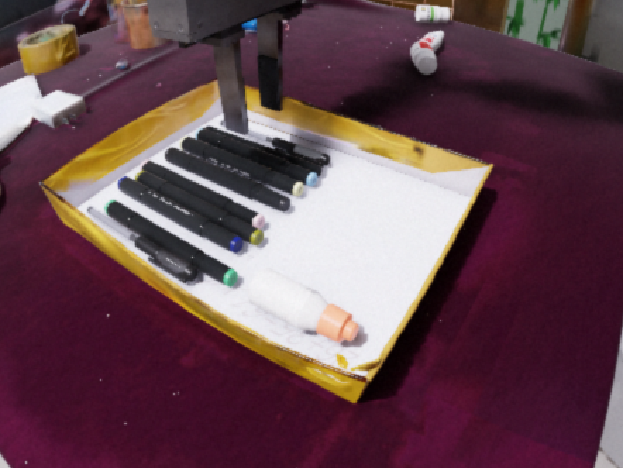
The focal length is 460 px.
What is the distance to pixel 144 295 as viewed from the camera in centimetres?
32.9

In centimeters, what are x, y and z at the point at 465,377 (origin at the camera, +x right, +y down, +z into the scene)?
(9.5, 9.2, 27.1)

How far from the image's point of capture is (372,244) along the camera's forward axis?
0.360 metres

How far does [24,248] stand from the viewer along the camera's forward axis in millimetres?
365

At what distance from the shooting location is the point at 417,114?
51.5cm

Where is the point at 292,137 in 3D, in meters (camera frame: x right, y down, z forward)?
(-0.021, -0.101, 0.479)

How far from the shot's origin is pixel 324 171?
433 mm

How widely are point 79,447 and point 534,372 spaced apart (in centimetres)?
29.2

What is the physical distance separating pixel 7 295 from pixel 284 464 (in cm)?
26.2

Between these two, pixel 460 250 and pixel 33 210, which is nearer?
pixel 460 250

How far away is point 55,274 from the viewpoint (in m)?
0.343

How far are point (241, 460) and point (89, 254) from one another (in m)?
0.218

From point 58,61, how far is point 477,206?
0.698 metres

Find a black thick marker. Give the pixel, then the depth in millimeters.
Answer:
[183,162], 427 millimeters

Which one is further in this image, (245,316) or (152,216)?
(152,216)

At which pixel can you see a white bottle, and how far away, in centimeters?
(265, 288), 29.5 centimeters

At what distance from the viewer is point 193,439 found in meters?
0.249

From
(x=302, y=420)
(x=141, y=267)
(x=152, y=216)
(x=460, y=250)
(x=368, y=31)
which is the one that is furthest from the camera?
(x=368, y=31)

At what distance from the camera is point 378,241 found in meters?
0.362
